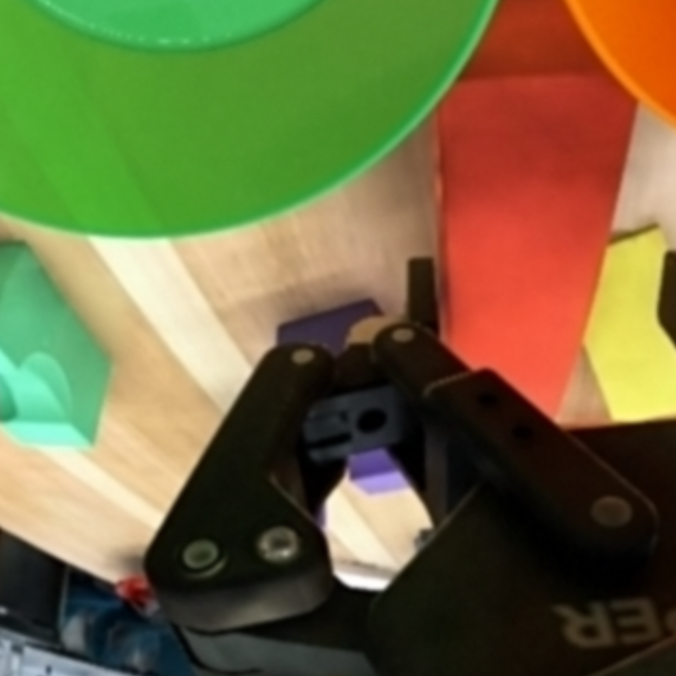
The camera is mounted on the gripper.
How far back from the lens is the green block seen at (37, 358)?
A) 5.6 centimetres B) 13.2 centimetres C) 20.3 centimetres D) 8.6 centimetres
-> C)
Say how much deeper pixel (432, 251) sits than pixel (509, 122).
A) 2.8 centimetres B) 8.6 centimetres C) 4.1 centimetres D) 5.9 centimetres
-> B)
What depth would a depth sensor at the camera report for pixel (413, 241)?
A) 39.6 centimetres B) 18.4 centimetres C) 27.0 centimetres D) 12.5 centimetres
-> B)
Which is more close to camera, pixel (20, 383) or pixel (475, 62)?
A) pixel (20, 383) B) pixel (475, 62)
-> B)
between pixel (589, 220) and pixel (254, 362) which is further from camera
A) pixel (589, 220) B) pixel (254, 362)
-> B)
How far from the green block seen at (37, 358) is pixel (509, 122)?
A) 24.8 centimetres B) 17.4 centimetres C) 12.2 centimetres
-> B)
